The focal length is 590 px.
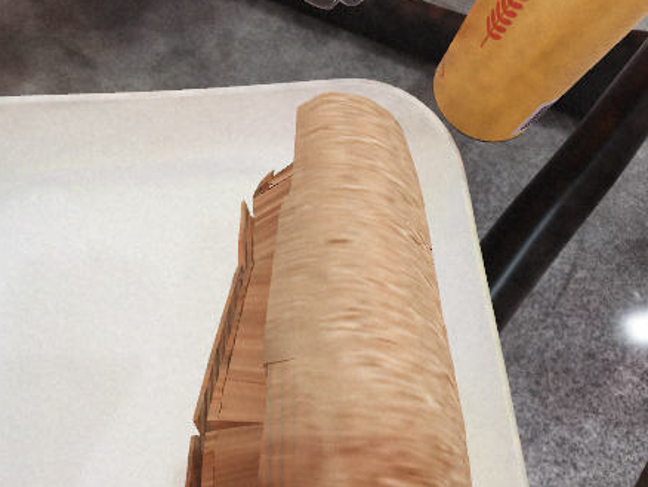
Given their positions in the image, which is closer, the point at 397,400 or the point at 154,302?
the point at 397,400

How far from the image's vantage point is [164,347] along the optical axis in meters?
0.31

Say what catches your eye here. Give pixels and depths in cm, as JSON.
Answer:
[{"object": "brown rounded block", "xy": [326, 379], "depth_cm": 11.6}]

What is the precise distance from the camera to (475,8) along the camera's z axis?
0.950ft

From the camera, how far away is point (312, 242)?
0.450 ft

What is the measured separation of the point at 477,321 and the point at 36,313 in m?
0.22

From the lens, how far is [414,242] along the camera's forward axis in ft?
0.50

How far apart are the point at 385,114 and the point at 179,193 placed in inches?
7.24

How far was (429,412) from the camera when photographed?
0.398 ft

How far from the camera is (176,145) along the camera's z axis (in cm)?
29.9

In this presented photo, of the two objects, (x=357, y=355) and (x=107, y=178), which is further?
(x=107, y=178)

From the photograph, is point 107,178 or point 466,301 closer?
point 466,301

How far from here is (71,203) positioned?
31.9 cm

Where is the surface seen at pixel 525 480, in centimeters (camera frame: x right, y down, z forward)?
(7.8, 9.0, 24.1)

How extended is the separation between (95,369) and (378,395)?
227mm

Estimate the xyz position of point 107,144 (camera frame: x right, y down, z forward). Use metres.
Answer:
(-0.108, -0.050, 0.290)

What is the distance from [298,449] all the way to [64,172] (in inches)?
10.00

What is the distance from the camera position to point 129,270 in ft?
1.03
